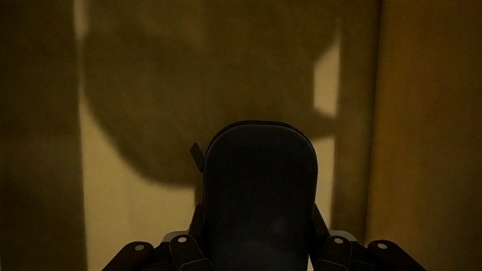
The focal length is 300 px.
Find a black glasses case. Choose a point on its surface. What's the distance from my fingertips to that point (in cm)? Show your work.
Where the fingertips would meet: pixel (255, 213), depth ≈ 18.9 cm
Black glasses case: pixel (246, 164), depth ≈ 14.7 cm
Ahead = object depth - fingertip depth = 14.7 - 18.9 = -4.2 cm
Right of the fingertips ≈ -0.6 cm
Down from the fingertips ≈ -3.5 cm
Distance = sqrt(ahead^2 + right^2 + down^2) = sqrt((-4.2)^2 + (-0.6)^2 + (-3.5)^2) = 5.5 cm
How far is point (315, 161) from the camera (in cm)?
15.3
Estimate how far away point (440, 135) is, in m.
0.14
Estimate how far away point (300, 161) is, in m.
0.15
